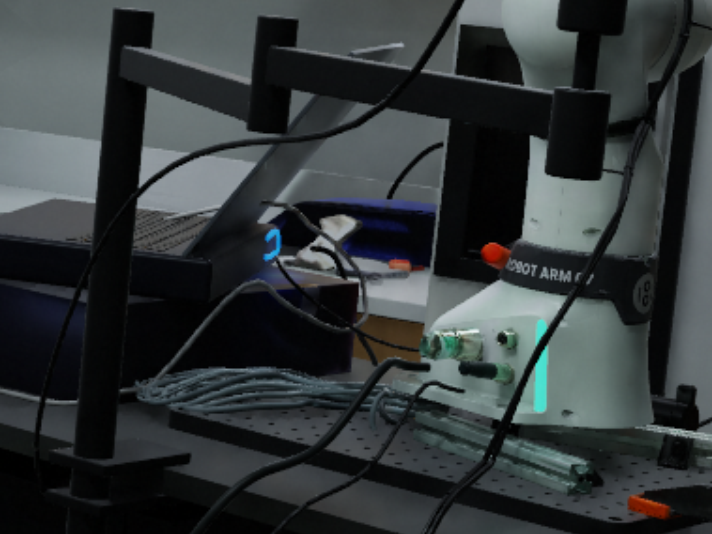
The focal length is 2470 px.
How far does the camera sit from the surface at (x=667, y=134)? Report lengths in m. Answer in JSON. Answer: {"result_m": 3.36}
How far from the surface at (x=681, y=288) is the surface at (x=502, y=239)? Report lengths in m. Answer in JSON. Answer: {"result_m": 0.27}
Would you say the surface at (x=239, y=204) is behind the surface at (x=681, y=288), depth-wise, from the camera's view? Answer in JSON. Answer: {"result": false}
